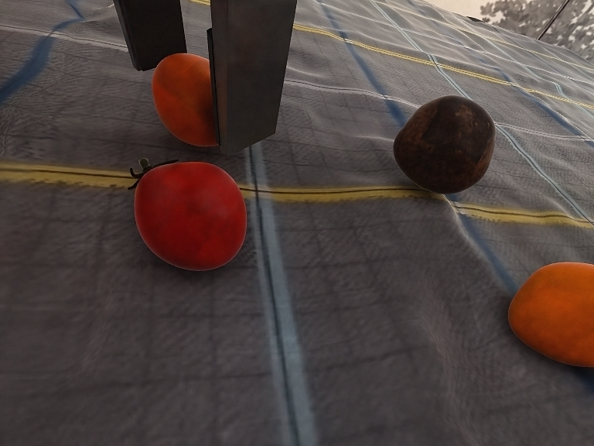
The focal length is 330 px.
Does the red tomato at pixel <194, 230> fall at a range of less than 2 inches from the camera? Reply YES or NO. NO
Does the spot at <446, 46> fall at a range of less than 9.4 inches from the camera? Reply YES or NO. NO
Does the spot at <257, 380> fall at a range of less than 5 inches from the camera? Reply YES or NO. YES
